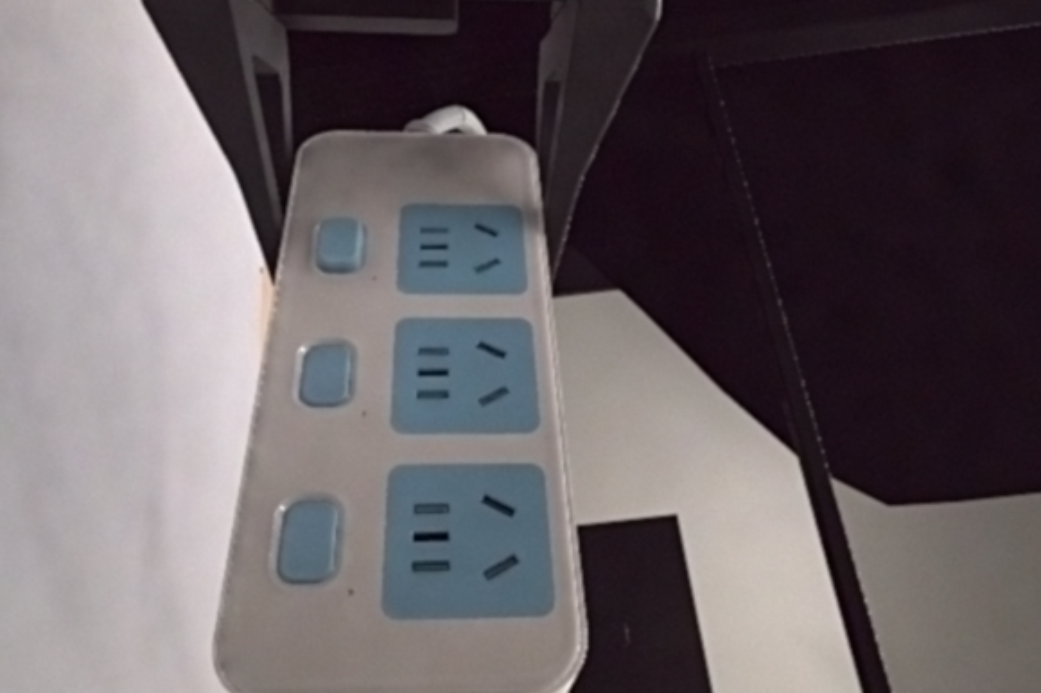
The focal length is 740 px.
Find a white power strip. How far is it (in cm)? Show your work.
Pixel: (359, 478)
Opposite edges: (249, 424), (570, 480)
Apparent span = √((570 − 249)² + (480 − 424)²) = 326 px
True span ≈ 7.2 cm
Distance = focal length × true span ÷ apparent span = 740 × 7.2 ÷ 326 = 16.3 cm
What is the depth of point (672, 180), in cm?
145.1
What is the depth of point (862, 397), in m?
1.267
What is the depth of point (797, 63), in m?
1.551
